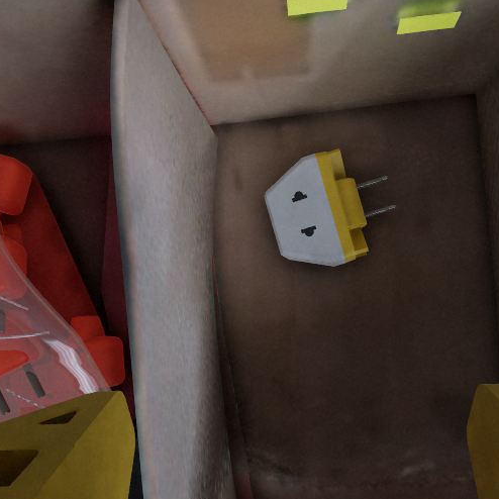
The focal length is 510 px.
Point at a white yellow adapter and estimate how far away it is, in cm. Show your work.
Position in the image: (312, 193)
Edge pixels: (316, 153), (347, 262)
Apparent size = sqrt((347 - 316)**2 + (262 - 153)**2) = 113 px
Actual size ~ 5.8 cm
Distance from the camera = focal length * actual size / apparent size = 510 * 5.8 / 113 = 26.2 cm
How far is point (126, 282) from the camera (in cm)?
16.5
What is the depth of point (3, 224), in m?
0.281
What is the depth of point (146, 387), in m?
0.169
